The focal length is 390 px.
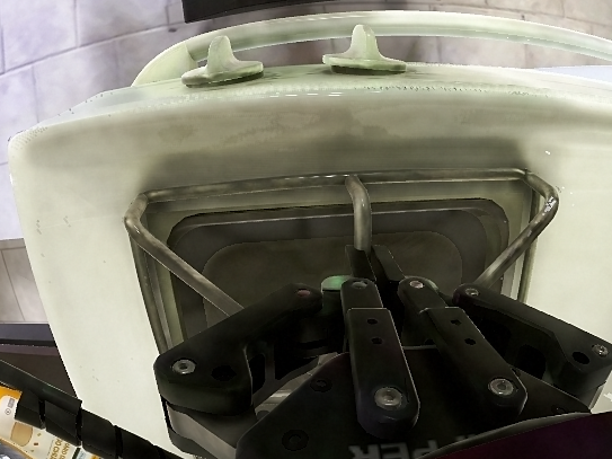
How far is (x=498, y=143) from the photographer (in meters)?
0.186

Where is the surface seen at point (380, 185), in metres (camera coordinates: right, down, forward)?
(0.037, -0.022, 0.193)

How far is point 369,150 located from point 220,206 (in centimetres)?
7.9

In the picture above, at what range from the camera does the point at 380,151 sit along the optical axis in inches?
7.34

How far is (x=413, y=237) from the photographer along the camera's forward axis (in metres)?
0.224

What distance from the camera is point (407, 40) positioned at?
992 millimetres

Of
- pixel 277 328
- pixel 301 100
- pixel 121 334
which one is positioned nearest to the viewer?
pixel 277 328

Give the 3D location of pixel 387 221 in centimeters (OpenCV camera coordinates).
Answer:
(4.5, -0.4, 21.5)

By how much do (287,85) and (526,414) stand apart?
0.174 metres

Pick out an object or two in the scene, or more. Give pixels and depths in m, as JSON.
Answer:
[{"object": "grate", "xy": [218, 298], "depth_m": 0.163}, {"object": "stove", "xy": [303, 25], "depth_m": 0.281}]

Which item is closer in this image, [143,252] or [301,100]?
[301,100]

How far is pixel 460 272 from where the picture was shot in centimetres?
23.1

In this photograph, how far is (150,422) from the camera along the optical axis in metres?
0.238

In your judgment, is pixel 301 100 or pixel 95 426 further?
pixel 301 100

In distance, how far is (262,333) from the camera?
0.323 ft

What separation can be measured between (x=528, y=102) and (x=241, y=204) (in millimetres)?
155

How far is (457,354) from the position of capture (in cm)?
8.2

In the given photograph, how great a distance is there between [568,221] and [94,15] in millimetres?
1233
